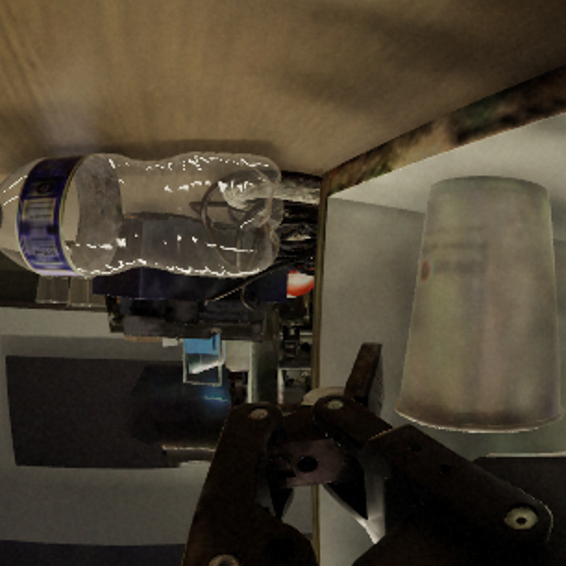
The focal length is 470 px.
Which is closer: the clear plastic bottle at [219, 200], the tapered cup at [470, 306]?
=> the tapered cup
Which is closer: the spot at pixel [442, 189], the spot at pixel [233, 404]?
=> the spot at pixel [442, 189]
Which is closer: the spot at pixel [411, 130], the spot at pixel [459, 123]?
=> the spot at pixel [459, 123]
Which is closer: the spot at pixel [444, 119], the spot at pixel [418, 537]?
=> the spot at pixel [418, 537]
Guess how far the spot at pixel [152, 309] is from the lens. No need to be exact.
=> 19 inches
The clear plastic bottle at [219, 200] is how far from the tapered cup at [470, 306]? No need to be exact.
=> 5 inches
